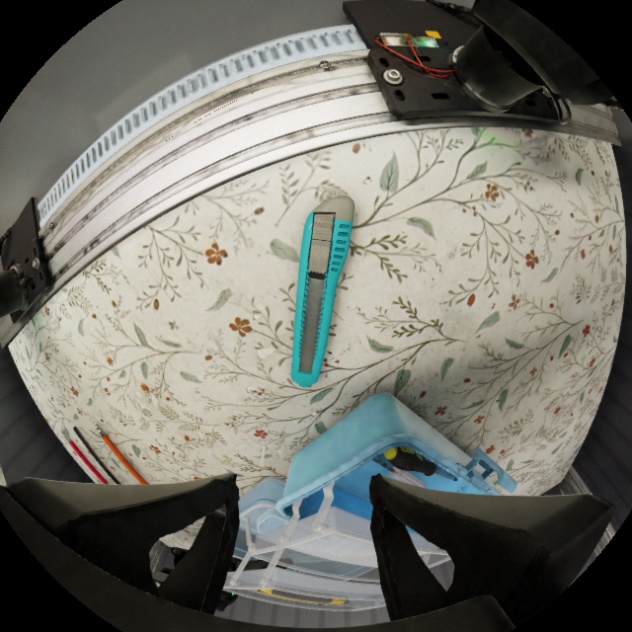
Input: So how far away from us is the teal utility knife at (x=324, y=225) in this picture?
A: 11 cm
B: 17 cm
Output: B
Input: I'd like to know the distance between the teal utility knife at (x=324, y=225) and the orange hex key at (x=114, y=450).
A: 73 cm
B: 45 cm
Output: B
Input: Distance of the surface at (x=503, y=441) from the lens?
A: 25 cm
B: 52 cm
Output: A
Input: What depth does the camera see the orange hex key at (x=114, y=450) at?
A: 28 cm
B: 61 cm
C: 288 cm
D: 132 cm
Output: A
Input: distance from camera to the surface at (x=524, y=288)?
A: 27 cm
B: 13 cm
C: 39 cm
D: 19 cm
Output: D
